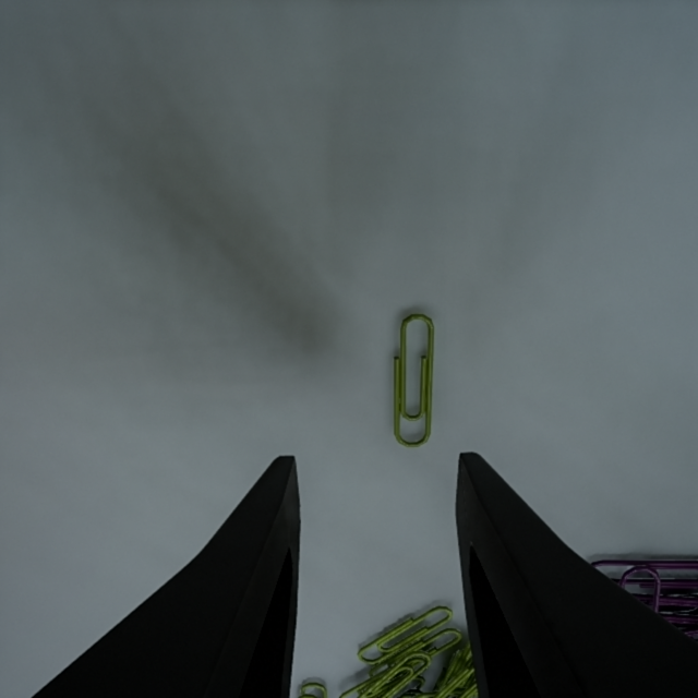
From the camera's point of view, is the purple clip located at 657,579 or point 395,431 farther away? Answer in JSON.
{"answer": "purple clip located at 657,579"}

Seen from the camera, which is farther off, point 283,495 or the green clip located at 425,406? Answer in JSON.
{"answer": "green clip located at 425,406"}

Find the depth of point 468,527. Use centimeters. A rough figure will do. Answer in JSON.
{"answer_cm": 10}

